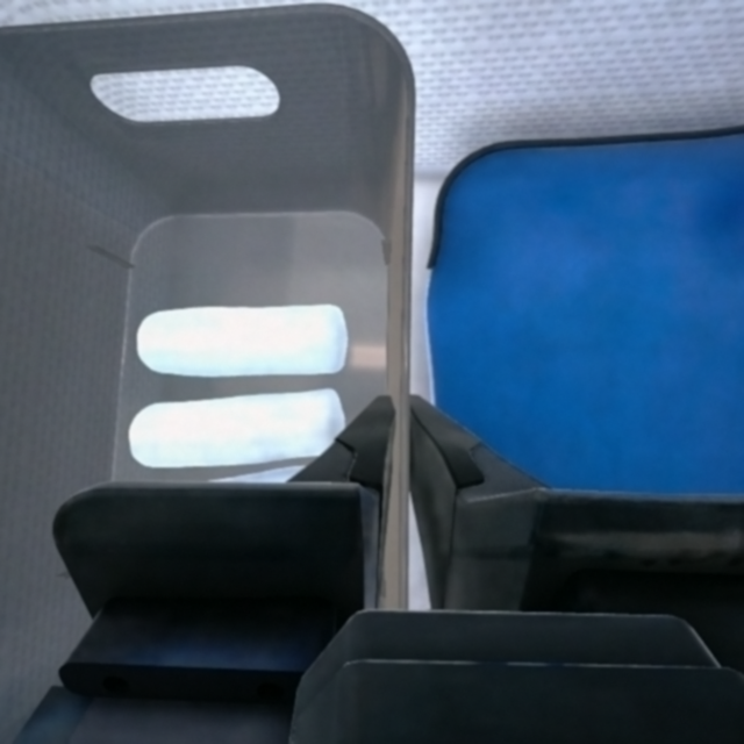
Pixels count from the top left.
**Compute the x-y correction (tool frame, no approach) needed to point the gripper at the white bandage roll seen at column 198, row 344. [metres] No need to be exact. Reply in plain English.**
Shift 0.07 m left and 0.01 m up.

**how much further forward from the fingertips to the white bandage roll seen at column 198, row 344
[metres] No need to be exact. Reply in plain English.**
About 0.04 m, forward only.

